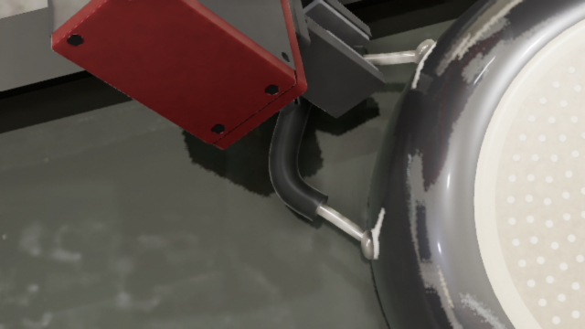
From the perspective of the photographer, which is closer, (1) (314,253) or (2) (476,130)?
(2) (476,130)

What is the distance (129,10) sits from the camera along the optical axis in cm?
37.3

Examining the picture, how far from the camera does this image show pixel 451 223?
43.8cm

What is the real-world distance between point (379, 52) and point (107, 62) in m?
0.191

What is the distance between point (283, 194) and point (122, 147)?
92 mm

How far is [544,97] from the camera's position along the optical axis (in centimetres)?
43.9

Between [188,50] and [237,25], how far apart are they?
0.064 ft

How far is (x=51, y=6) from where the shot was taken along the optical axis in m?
0.392

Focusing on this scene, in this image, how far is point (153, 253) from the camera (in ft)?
1.786

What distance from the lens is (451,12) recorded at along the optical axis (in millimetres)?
549

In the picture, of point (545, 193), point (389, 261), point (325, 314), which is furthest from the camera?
point (325, 314)

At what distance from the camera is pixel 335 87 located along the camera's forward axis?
49.9cm

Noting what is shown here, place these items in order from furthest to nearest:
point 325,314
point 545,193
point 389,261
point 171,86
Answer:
point 325,314 > point 389,261 > point 545,193 > point 171,86

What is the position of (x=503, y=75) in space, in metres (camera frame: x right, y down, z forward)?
(0.081, -0.034, 0.443)

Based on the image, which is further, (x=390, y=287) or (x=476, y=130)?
(x=390, y=287)

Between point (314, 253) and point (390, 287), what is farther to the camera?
point (314, 253)

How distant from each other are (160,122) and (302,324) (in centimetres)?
11.7

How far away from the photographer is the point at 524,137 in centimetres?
43.8

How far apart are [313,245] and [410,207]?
0.100 m

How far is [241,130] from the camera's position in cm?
42.6

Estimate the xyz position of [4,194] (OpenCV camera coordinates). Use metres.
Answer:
(-0.137, 0.014, 0.551)

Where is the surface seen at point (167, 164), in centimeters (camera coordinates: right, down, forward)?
(-5.9, 0.0, 54.9)
